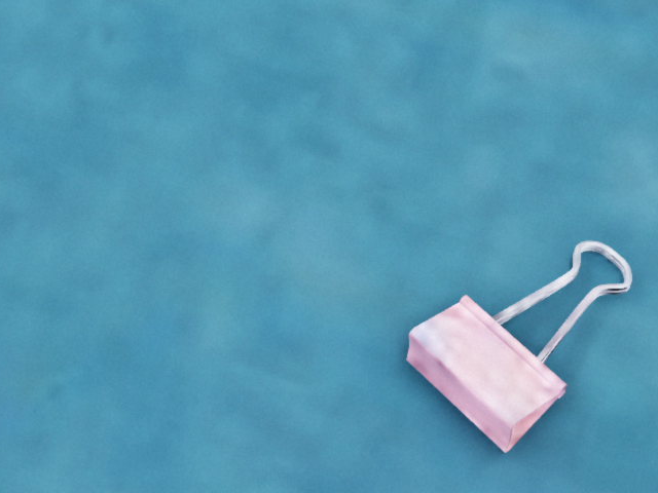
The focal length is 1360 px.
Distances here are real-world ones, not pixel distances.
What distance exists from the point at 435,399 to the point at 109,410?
0.08 metres

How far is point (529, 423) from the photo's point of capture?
30.7cm

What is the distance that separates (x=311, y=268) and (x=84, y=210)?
60mm

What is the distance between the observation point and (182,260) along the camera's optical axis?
334 mm

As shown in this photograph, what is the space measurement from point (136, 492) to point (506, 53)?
147 mm

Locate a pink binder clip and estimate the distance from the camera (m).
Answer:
(490, 359), 0.307 m

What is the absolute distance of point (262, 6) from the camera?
1.202ft

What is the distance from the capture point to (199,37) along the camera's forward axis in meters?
0.36

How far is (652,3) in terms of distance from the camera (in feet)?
1.18

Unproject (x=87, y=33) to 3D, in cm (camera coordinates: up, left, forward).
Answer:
(5.7, 6.5, 36.6)

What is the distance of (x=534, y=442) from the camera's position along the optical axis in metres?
0.31

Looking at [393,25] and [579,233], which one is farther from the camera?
[393,25]

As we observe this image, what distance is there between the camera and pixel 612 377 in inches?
12.38

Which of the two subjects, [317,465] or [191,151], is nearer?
[317,465]

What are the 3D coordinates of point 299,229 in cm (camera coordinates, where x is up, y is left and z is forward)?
(0.4, 0.7, 33.6)

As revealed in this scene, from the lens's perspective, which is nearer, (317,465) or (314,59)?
(317,465)

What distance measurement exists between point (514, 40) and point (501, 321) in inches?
3.26

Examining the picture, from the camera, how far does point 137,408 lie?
12.49 inches
